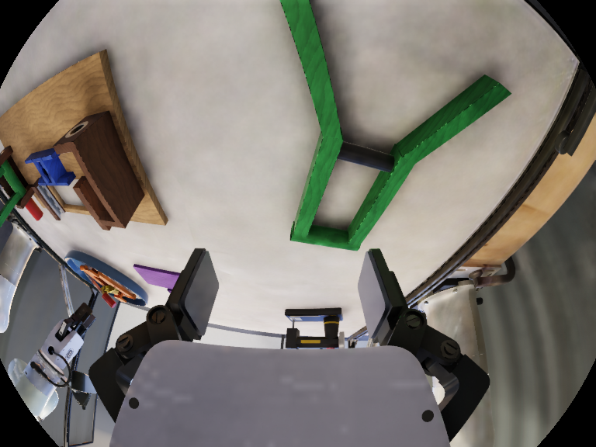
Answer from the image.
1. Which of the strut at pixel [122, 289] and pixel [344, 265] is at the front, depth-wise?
pixel [344, 265]
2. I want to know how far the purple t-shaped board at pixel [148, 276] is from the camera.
344 mm
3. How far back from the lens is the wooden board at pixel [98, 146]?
107 mm
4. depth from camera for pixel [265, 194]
182 mm
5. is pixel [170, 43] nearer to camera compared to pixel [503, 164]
yes
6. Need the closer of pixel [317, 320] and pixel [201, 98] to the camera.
pixel [201, 98]
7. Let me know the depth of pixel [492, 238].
216 mm
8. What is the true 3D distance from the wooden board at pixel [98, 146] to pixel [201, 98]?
83 mm
